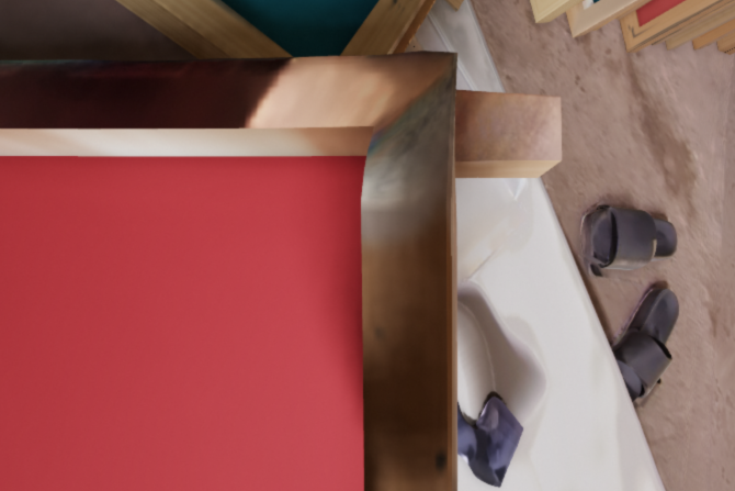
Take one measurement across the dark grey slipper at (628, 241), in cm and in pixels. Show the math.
True size ~ 11.4 cm
Opposite edges: (625, 270), (633, 208)
Size in the image = sqrt((633 - 625)**2 + (270 - 208)**2) = 63 px
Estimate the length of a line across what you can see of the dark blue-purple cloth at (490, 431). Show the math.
True size ~ 11.1 cm
Opposite edges: (490, 397), (490, 485)
Size in the image = 485 - 397 = 88 px
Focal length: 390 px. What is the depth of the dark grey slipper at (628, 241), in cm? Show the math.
Distance = focal length * true size / size in the image = 390 * 11.4 / 63 = 70.6 cm
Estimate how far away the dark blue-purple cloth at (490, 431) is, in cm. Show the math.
Distance = focal length * true size / size in the image = 390 * 11.1 / 88 = 49.2 cm
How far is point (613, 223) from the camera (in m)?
0.753
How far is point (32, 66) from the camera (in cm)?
17.0
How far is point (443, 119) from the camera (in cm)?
14.8
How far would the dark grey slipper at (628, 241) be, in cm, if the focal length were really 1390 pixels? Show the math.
Distance = focal length * true size / size in the image = 1390 * 11.4 / 63 = 251.5 cm
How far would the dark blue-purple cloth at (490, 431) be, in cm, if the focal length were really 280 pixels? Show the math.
Distance = focal length * true size / size in the image = 280 * 11.1 / 88 = 35.3 cm
